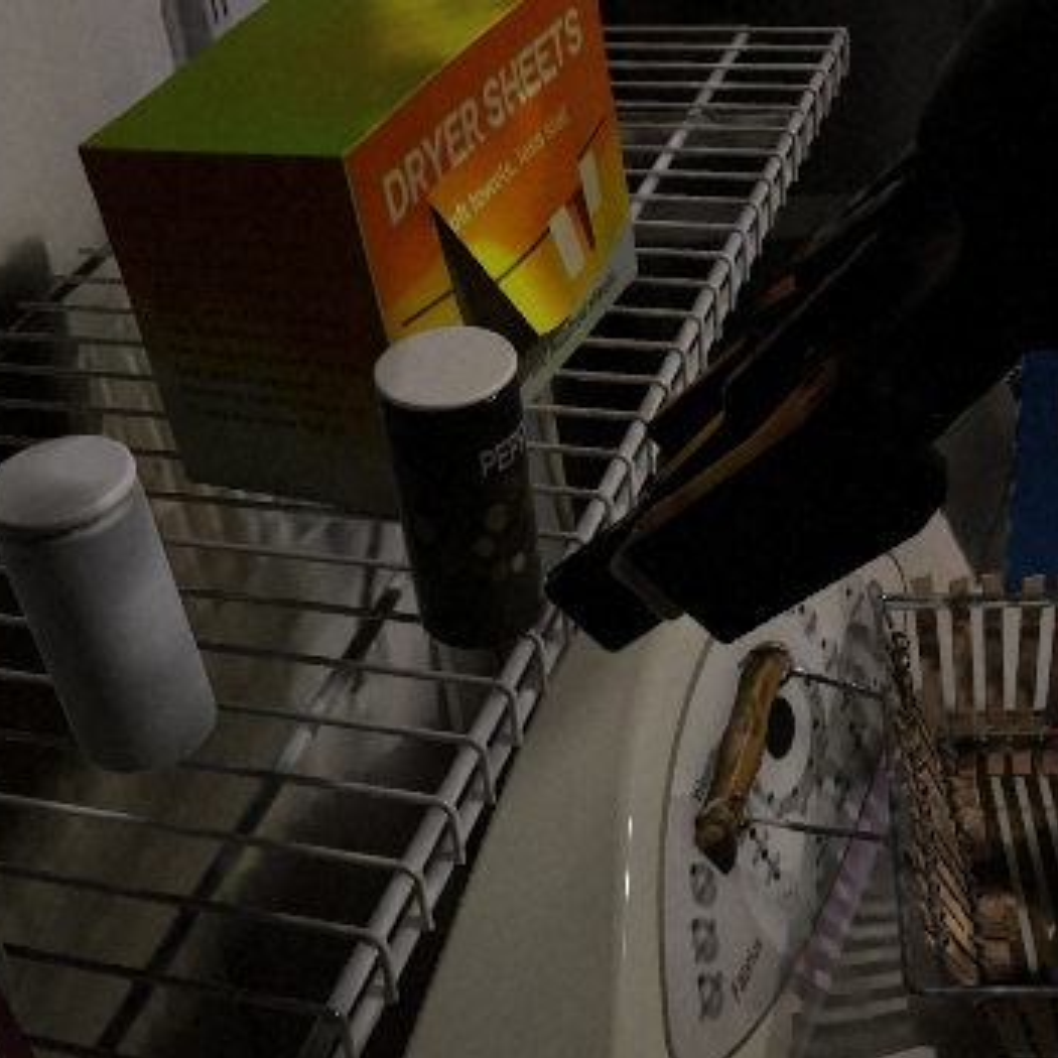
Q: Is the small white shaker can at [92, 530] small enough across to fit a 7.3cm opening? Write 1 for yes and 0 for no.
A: 1
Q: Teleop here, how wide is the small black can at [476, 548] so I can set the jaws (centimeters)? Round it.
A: 4
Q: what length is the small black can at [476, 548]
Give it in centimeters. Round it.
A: 10
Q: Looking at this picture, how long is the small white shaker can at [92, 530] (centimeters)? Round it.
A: 10
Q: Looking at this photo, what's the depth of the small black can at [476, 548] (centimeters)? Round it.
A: 49
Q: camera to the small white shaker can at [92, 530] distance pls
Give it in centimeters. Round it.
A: 44
